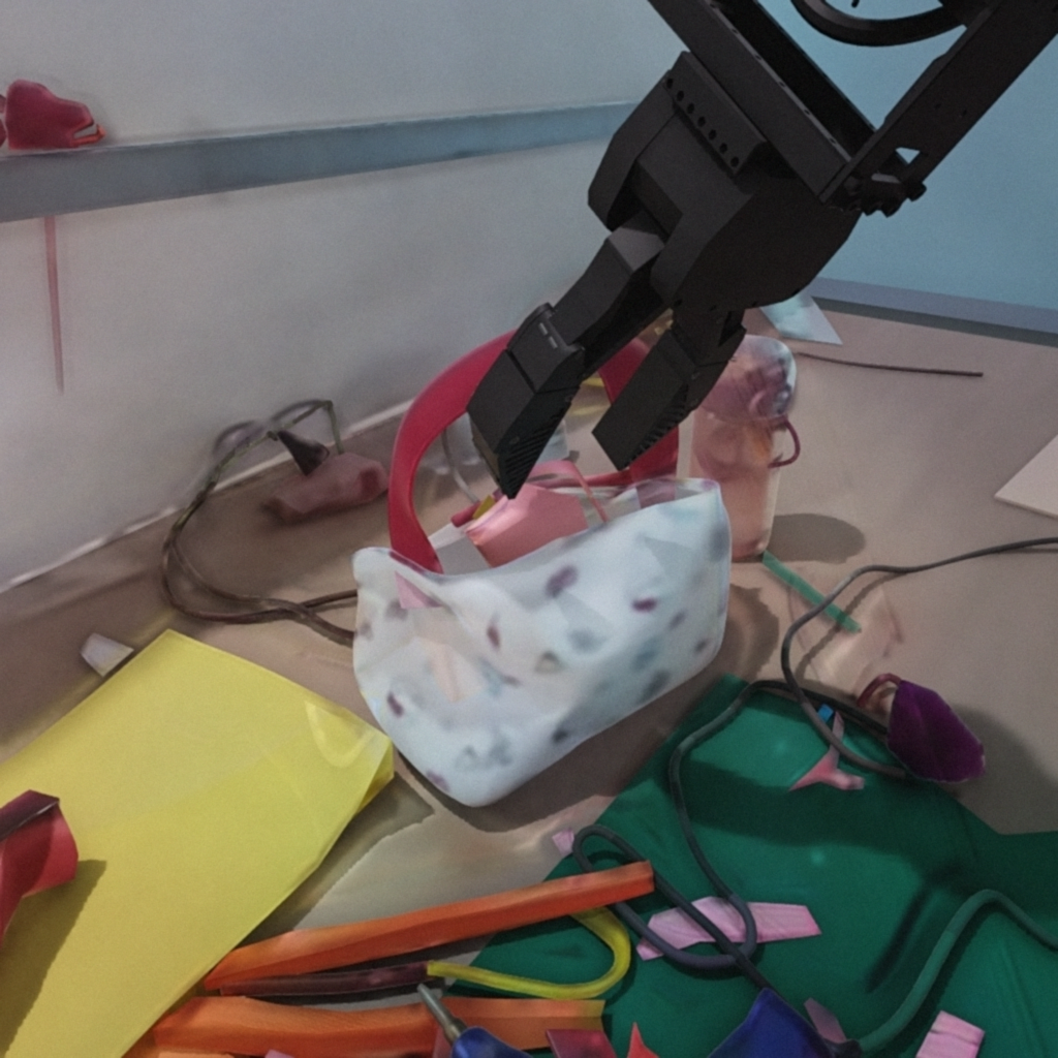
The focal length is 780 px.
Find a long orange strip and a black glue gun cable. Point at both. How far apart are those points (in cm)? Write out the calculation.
Long orange strip: at (428, 924), depth ≈ 33.6 cm
Black glue gun cable: at (647, 932), depth ≈ 33.8 cm
Difference in the image plane ≈ 9.5 cm
Depth difference = 33.8 - 33.6 = 0.2 cm
Straight-line distance = sqrt(difference in the image plane^2 + depth difference^2) = sqrt(9.5^2 + 0.2^2) = 9.5 cm
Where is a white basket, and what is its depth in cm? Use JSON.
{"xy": [548, 670], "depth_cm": 38.0}
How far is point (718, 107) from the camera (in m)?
0.230
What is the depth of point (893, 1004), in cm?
31.9
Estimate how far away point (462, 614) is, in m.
0.389
